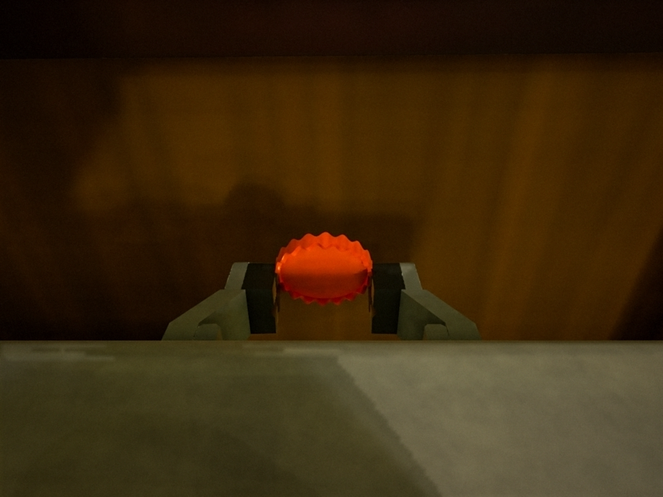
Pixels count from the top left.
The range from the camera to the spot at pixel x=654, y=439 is 0.081 meters.
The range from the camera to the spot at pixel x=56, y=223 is 0.256 meters.
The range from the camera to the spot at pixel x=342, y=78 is 0.205 meters.
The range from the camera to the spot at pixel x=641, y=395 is 0.089 meters.
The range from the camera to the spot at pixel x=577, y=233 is 0.249 meters.
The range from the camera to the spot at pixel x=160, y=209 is 0.249 meters.
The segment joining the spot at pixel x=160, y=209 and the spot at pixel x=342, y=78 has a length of 0.122 meters.
